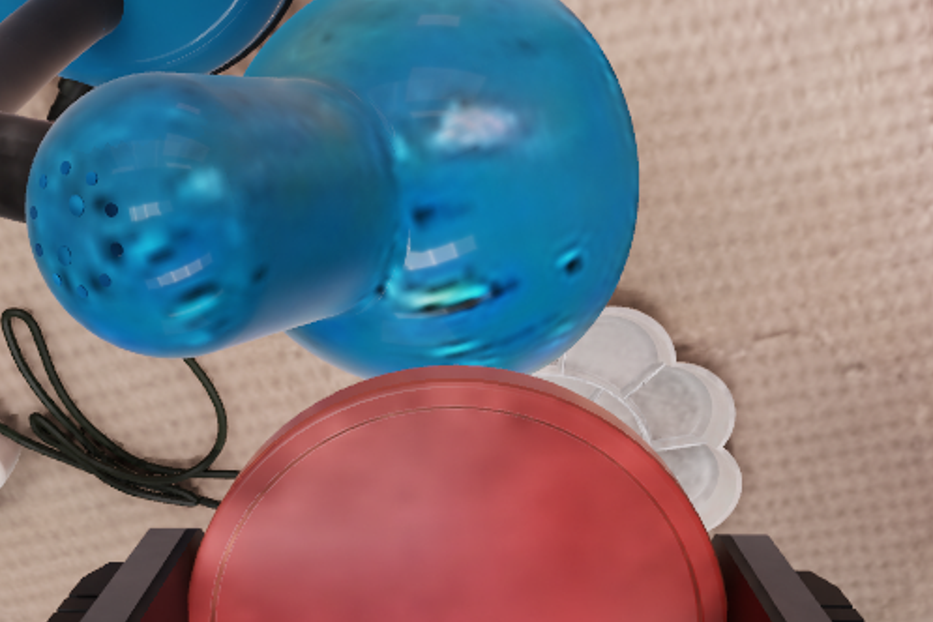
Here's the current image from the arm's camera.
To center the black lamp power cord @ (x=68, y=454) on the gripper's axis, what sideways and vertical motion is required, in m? 0.181 metres to the left / 0.088 metres down.
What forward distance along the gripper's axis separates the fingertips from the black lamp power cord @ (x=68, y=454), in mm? 337 millimetres.
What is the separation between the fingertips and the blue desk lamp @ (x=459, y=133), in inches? 4.6 inches.
